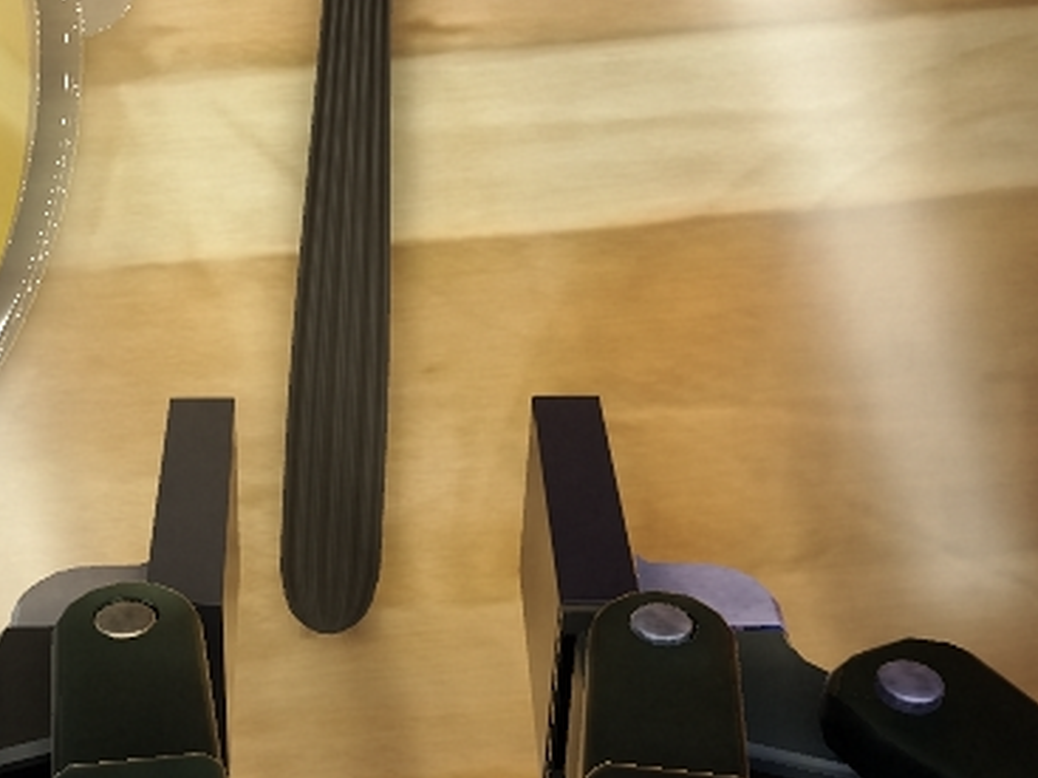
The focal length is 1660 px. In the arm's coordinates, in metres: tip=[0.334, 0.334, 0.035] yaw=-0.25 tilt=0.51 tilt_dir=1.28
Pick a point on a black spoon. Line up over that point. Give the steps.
Black spoon: at (354, 222)
Where the gripper would land: (364, 455)
Gap right in the picture ≈ -0.002 m
Gap up in the picture ≈ 0.033 m
Picture right, in the arm's axes = (cos(yaw), sin(yaw)) = (cos(-0.25), sin(-0.25)) = (0.969, -0.247)
Picture up, in the arm's axes = (-sin(yaw), cos(yaw)) = (0.247, 0.969)
Move = gap right · picture right + gap up · picture up = -0.002 · (0.969, -0.247) + 0.033 · (0.247, 0.969) = (0.006, 0.032) m
Target = tip + move = (0.334, 0.334) + (0.006, 0.032) = (0.340, 0.366) m
Length of the move = √(0.006² + 0.032²) = 0.033 m
Lined up already (within 0.02 m)? 0.033 ≥ 0.02, so no
